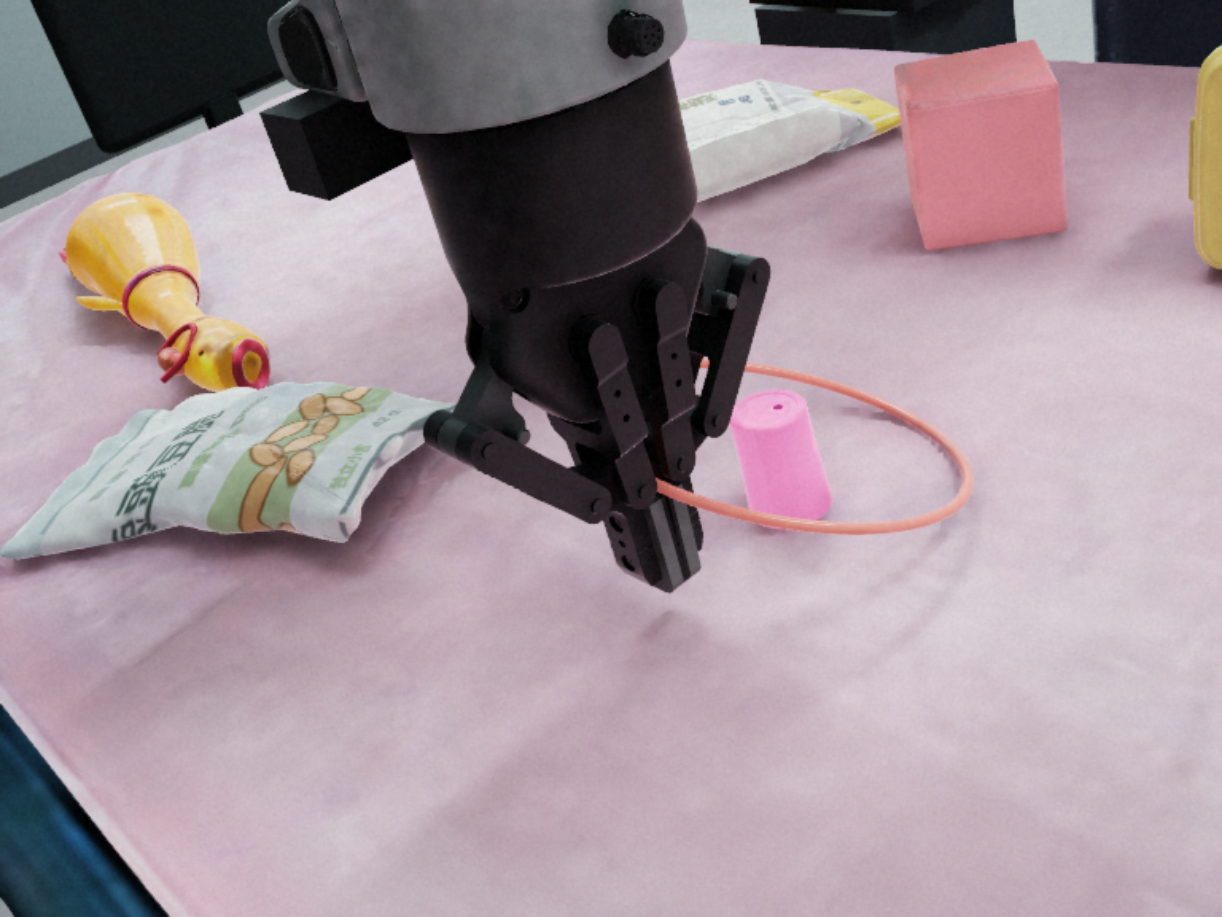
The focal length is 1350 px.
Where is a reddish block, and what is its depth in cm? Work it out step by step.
Location: (972, 117)
Edges: (971, 51), (998, 240)
Size in the image = sqrt((998 - 971)^2 + (240 - 51)^2) = 191 px
True size ≈ 9.3 cm
Depth = focal length * true size / size in the image = 1350 * 9.3 / 191 = 65.7 cm
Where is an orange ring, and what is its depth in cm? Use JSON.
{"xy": [968, 481], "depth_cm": 46.8}
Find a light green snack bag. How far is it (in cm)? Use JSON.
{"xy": [236, 464], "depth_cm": 57.2}
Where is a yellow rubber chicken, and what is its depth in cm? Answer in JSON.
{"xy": [108, 260], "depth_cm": 79.2}
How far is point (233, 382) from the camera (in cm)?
67.8
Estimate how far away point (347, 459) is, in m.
0.554
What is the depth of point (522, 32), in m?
0.318
